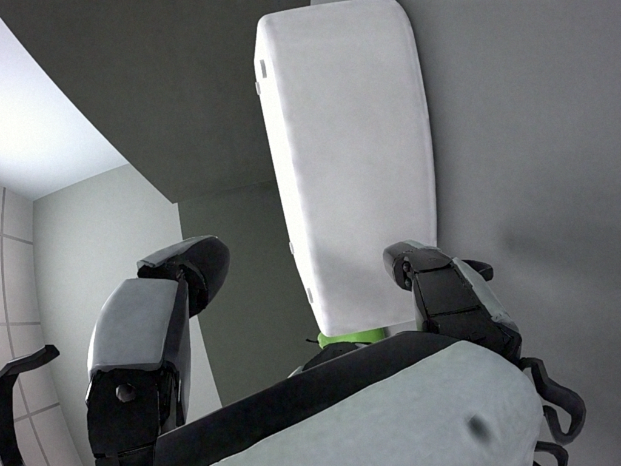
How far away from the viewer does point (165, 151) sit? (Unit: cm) It's 82.2cm away.
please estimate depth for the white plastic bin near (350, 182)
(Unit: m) The depth is 0.186m.
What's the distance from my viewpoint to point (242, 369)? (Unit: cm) Close to 112.2cm.
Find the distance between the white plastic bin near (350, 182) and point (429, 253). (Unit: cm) 8.3cm or so.
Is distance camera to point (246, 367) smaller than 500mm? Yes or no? no
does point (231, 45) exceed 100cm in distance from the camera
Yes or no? no
